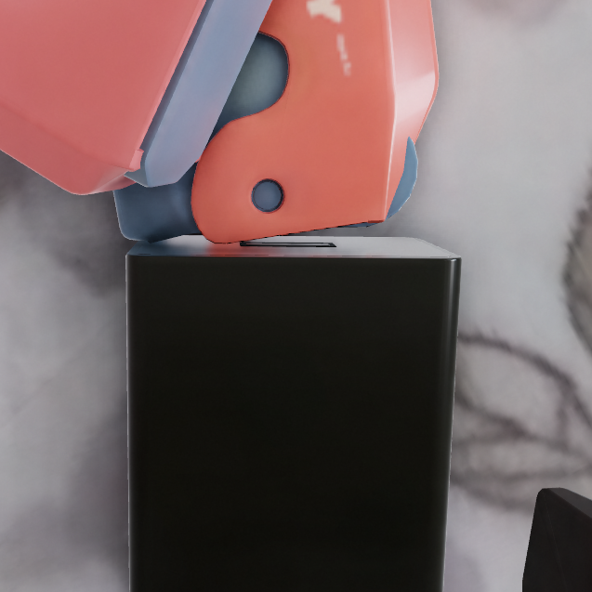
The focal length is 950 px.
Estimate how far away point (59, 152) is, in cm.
10.1
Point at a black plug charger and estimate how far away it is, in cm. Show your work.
Position in the image: (296, 494)
Edge pixels: (128, 460), (450, 463)
Size in pixels = √((450 - 128)² + (463 - 460)²) = 322 px
Physical size ≈ 4.0 cm
Distance = focal length × physical size / size in pixels = 950 × 4.0 / 322 = 11.8 cm
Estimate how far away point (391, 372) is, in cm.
11.4
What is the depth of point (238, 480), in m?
0.12
